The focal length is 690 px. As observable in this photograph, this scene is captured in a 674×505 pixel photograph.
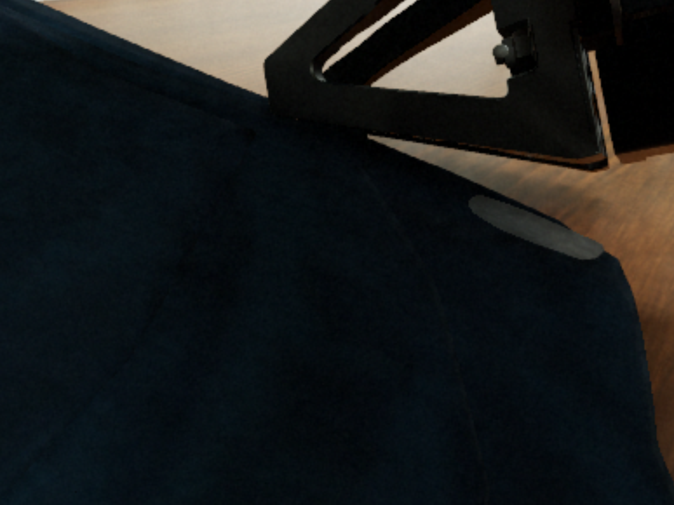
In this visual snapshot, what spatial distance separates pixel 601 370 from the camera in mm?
117

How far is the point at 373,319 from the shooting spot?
0.11 m

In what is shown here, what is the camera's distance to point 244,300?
105 millimetres

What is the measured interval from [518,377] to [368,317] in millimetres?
24

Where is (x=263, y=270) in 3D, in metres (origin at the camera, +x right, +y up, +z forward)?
(-0.012, -0.003, 0.113)

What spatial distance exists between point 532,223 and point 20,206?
10.8 cm

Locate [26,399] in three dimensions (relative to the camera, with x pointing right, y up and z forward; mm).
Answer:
(-37, -17, 77)

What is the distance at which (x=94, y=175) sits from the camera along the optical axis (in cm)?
12.5

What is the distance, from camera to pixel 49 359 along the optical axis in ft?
0.27

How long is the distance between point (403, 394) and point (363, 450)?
0.50 inches

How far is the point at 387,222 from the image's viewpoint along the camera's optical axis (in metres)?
0.14

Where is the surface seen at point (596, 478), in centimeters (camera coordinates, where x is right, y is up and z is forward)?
(3.3, -2.9, 9.8)

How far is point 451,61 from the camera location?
1.037 feet

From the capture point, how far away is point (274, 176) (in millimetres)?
144

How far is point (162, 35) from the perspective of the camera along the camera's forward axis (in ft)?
0.92
